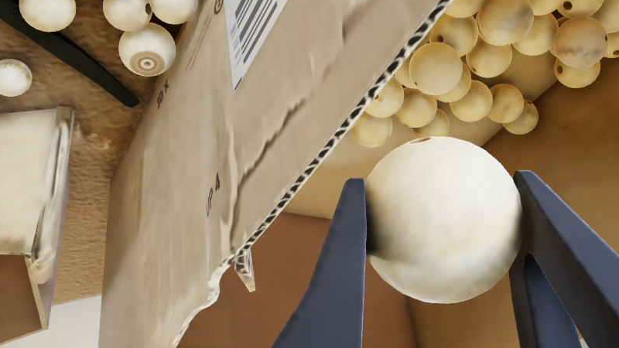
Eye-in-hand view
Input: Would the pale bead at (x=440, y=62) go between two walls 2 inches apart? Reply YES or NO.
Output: YES
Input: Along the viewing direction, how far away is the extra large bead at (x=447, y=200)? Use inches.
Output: 3.5
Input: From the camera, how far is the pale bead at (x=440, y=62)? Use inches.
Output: 11.8
